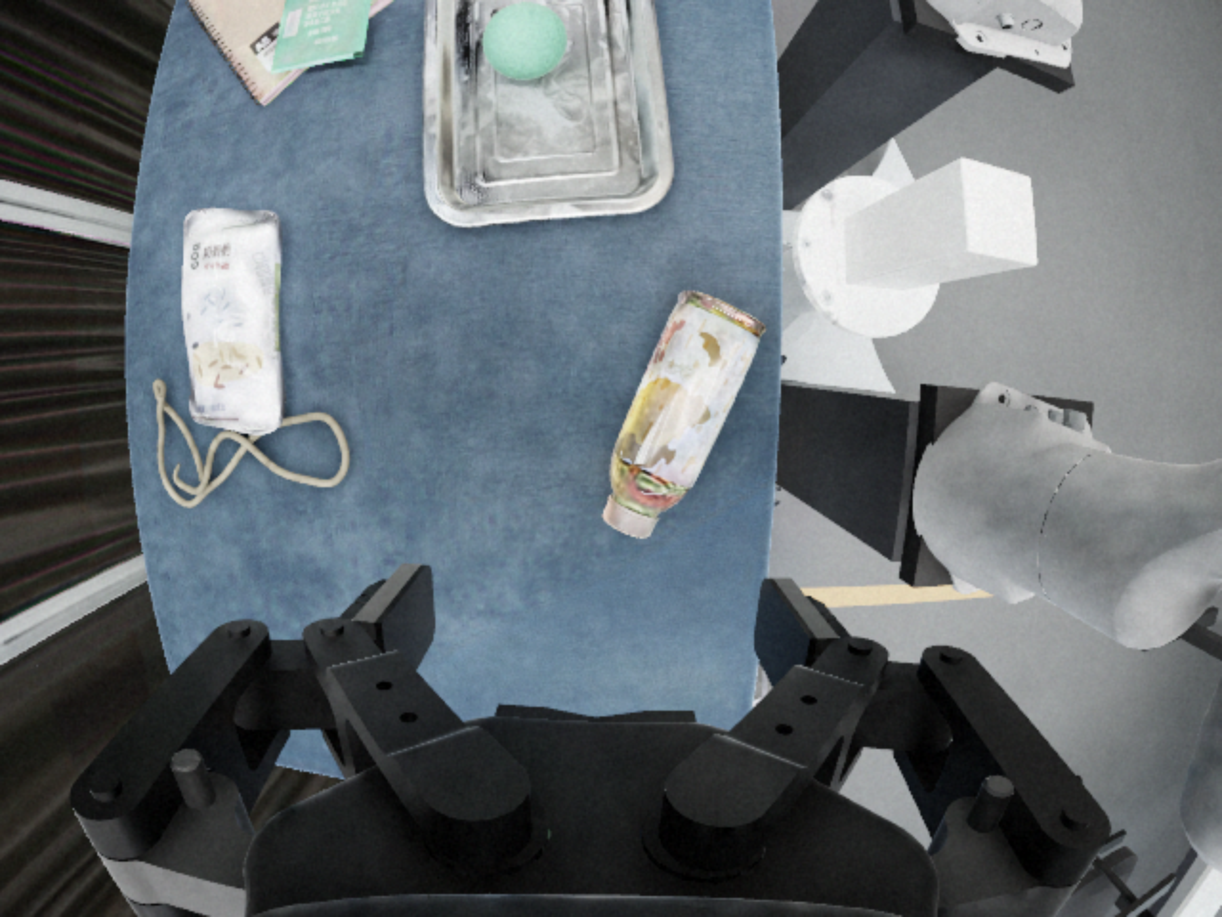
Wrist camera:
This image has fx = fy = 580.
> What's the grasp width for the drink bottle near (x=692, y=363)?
It's about 6.2 centimetres across.
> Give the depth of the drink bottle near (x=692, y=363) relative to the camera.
Somewhere near 36.3 centimetres.
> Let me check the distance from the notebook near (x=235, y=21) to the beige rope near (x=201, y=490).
43.2 centimetres or so.
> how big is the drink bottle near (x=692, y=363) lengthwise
About 15.1 centimetres, I think.
